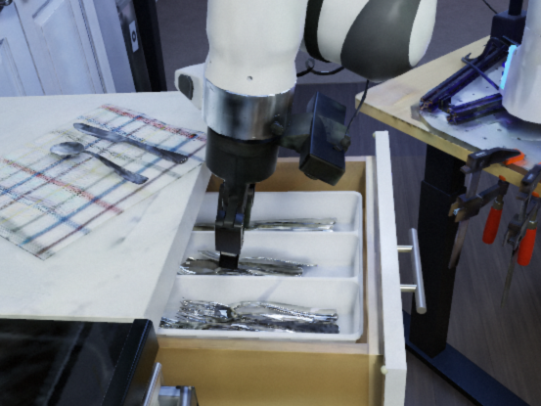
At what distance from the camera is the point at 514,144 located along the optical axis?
1063 millimetres

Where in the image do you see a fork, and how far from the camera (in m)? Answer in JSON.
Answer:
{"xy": [305, 326], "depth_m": 0.753}

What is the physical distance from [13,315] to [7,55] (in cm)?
108.0

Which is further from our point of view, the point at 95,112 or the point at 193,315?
the point at 95,112

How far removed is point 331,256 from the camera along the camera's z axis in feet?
2.793

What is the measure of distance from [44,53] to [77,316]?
4.188ft

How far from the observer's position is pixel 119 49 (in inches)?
89.58

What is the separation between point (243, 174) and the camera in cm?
60.8

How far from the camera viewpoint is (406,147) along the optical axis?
2532 millimetres

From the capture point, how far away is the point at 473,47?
143.1 centimetres

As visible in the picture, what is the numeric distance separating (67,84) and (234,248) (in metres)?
1.339

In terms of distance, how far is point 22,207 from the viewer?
72.7cm

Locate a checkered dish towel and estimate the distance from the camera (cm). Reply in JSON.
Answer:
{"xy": [11, 185], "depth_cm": 77.2}

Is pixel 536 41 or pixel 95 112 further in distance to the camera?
pixel 536 41

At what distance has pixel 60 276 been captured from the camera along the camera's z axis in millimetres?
623

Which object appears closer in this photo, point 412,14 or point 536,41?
point 412,14

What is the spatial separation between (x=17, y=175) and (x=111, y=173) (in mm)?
127

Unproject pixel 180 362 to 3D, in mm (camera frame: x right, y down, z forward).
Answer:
(-97, 171, 659)

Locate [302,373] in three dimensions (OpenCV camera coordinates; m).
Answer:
(0.034, 0.178, 0.647)

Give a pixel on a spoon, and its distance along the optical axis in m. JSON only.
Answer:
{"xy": [78, 147], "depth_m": 0.824}

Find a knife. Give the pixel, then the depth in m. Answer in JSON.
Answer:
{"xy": [173, 157], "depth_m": 0.784}
